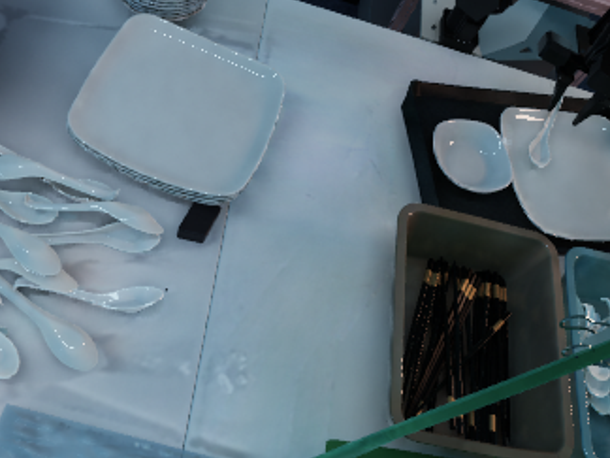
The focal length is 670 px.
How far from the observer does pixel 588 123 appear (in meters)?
1.12

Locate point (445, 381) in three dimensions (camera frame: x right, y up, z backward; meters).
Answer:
(0.175, -0.190, -0.823)

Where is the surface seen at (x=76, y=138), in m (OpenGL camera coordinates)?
(-0.272, 0.107, -0.809)

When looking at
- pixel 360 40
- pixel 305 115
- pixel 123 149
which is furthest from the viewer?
pixel 360 40

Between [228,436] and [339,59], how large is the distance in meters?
0.60

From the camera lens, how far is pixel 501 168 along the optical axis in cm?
101.0

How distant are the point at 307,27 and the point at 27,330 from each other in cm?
62.3

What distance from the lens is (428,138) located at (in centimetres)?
102.4

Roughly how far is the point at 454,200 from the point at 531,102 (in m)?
0.27

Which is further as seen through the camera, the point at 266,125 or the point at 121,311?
the point at 266,125

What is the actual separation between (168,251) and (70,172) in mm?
157

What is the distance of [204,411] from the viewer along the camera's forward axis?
29.48 inches

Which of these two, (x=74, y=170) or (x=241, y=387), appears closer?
(x=241, y=387)

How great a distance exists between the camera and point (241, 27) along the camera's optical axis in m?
1.03

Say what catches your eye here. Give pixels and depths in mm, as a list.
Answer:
- white plate (593,151): 1102 mm
- brown bin (537,347): 838 mm
- white spoon (543,159): 1056 mm

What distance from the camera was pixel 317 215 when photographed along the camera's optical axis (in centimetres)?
91.0

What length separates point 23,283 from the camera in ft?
2.43

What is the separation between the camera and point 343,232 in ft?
2.98
